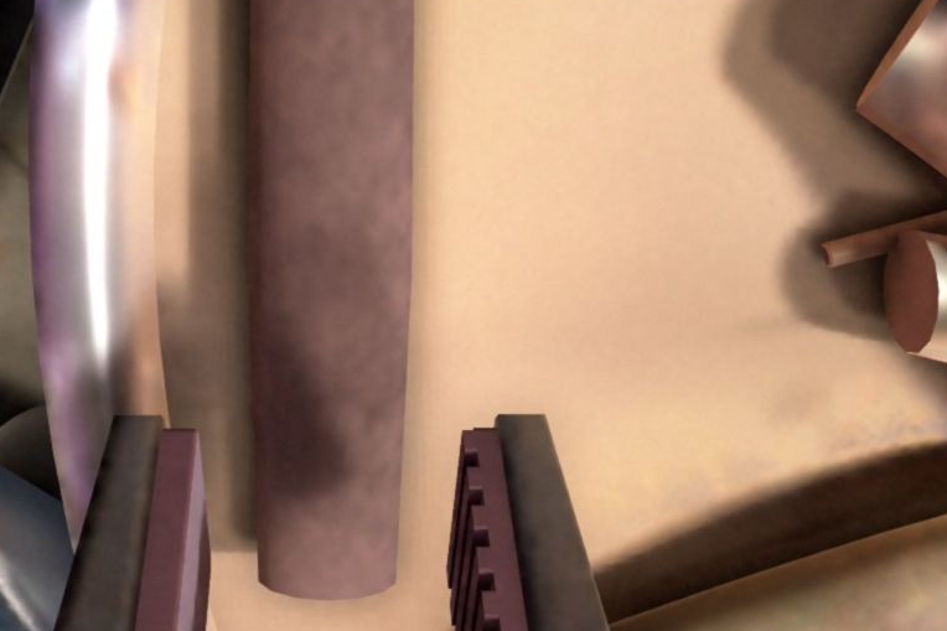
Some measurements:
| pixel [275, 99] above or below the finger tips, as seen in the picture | Above. |
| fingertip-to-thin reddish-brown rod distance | 7.0 cm. |
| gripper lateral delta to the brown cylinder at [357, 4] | Right by 0.3 cm. |
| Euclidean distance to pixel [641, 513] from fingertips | 5.5 cm. |
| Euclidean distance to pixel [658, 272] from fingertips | 5.3 cm. |
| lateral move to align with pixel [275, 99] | Left by 0.5 cm. |
